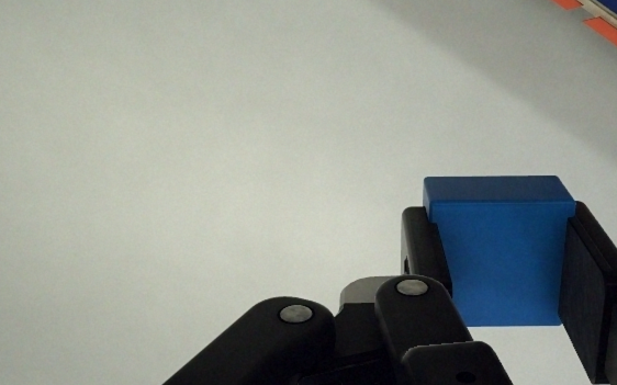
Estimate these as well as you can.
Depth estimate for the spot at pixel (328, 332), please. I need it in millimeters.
116 mm
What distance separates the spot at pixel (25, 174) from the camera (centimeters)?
30.7 cm
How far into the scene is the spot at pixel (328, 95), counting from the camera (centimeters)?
28.9 cm
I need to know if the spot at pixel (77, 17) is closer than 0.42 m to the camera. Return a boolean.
True
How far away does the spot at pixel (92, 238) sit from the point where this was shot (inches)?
12.5 in
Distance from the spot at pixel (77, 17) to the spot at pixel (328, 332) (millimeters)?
202 mm
